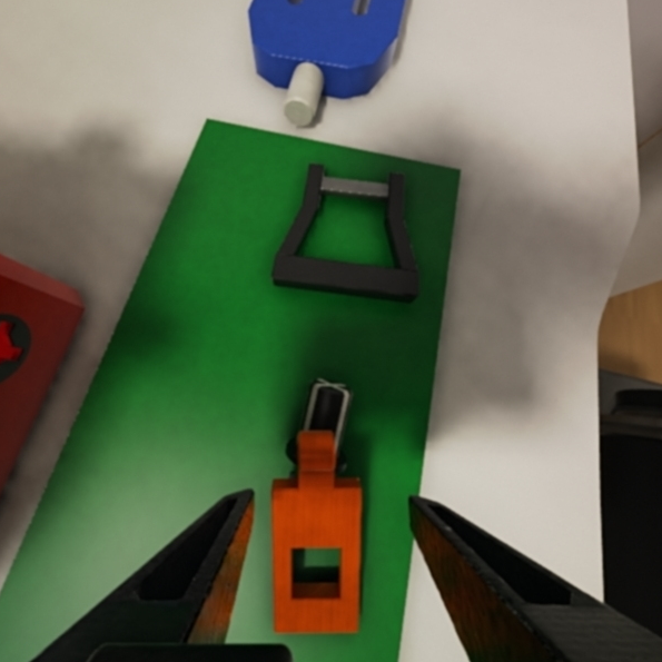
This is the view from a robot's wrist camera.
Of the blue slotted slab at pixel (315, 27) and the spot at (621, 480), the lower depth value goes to the blue slotted slab at pixel (315, 27).
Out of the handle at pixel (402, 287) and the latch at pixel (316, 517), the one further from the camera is the handle.
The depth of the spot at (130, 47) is 0.175 meters.
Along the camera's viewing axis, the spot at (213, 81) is 0.174 meters out.
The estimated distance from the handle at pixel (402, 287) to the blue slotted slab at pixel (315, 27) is 0.164 meters.
